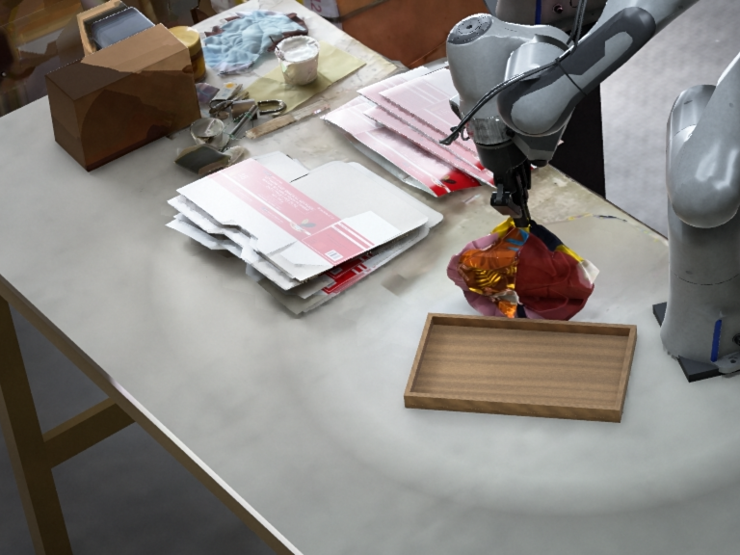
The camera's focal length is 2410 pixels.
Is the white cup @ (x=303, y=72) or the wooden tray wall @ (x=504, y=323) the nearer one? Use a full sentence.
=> The white cup @ (x=303, y=72) and the wooden tray wall @ (x=504, y=323) differ in depth, and the closer of them is the wooden tray wall.
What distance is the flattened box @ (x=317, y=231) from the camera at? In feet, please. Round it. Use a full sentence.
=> Seen from the camera, the flattened box @ (x=317, y=231) lies at a depth of 13 ft.
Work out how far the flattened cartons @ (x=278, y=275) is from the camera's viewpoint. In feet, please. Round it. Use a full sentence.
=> Seen from the camera, the flattened cartons @ (x=278, y=275) lies at a depth of 12 ft.
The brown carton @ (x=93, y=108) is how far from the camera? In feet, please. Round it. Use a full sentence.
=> The estimated depth of the brown carton @ (x=93, y=108) from the camera is 13 ft.
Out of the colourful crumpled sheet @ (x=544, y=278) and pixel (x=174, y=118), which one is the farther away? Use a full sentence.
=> Comparing pixel (x=174, y=118) and the colourful crumpled sheet @ (x=544, y=278), the more distant object is pixel (x=174, y=118).
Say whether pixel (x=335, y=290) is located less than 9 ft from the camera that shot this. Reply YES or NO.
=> NO
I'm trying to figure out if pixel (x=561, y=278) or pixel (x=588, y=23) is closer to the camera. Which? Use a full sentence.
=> Between pixel (x=588, y=23) and pixel (x=561, y=278), the nearer to the camera turns out to be pixel (x=561, y=278).
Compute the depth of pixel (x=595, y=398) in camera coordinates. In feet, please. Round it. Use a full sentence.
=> The distance between the lens and pixel (x=595, y=398) is 12 ft.
